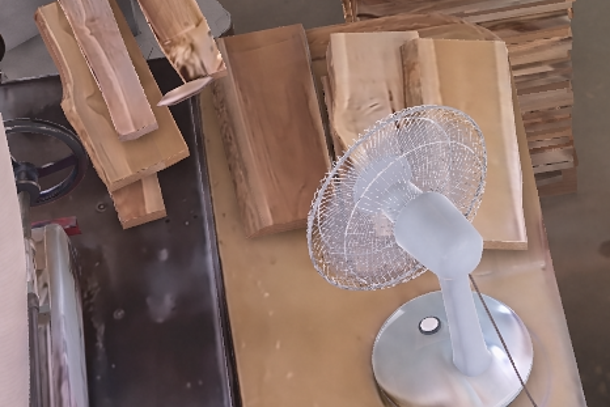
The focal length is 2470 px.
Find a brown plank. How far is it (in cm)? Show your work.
Pixel: (139, 207)
Endpoints: (115, 208), (160, 194)
Apparent span = sqrt((160 - 115)^2 + (208 - 194)^2) = 47 px
Actual span: about 8.5 cm
Distance from the camera = focal length * actual span / apparent span = 2470 * 8.5 / 47 = 446.7 cm
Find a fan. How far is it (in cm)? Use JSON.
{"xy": [418, 221], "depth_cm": 387.3}
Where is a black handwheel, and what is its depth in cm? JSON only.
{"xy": [22, 178], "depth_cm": 423.2}
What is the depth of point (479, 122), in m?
4.486
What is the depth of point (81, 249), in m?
4.395
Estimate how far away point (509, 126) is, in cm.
449.0
